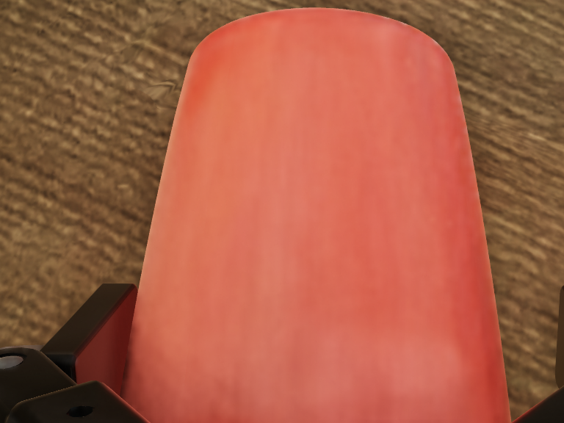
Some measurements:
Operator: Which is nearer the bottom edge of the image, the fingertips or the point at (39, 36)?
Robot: The fingertips
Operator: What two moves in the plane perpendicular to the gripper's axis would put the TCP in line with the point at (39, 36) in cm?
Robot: Left: 7.9 cm and up: 5.7 cm
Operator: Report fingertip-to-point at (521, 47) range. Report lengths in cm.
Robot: About 8.1 cm
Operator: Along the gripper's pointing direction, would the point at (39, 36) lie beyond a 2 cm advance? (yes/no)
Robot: Yes
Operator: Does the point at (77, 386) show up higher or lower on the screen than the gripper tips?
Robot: Lower
